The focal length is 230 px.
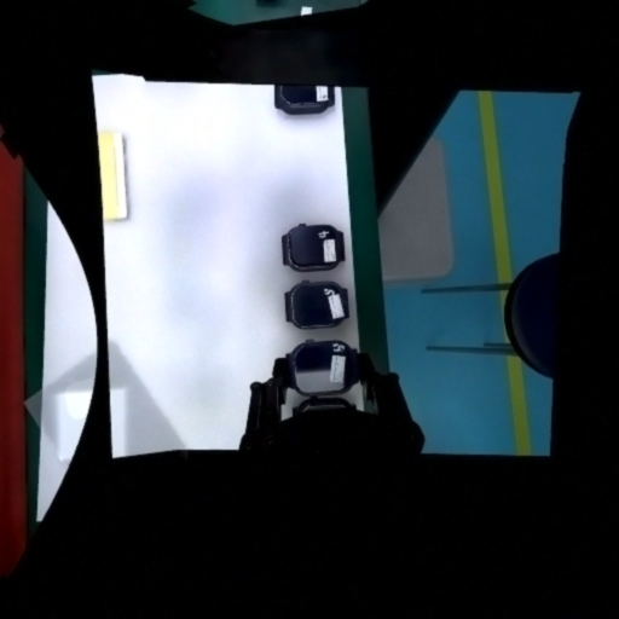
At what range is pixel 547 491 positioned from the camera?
12 mm

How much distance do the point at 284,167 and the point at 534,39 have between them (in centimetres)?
24.1

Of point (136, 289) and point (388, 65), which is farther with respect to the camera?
point (136, 289)

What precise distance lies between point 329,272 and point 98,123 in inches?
10.68

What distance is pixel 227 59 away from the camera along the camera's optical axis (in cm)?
1.2

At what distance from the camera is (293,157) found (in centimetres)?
21.6

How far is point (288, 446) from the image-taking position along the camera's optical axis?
108 millimetres

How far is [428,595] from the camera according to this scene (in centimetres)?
1.2

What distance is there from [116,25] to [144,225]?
0.865 ft

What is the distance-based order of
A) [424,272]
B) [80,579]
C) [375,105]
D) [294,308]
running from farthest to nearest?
[424,272], [375,105], [294,308], [80,579]

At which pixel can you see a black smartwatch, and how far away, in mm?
(322, 375), 170 mm

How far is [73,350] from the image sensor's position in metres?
0.21

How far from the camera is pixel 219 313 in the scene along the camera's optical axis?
0.21m

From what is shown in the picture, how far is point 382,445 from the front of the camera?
105 millimetres

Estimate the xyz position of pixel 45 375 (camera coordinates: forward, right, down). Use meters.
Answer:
(0.212, -0.248, 0.062)

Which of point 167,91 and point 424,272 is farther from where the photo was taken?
point 424,272

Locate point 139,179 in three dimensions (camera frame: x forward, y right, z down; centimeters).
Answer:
(21.8, -16.5, -12.6)

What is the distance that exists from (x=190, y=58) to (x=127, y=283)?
263 mm
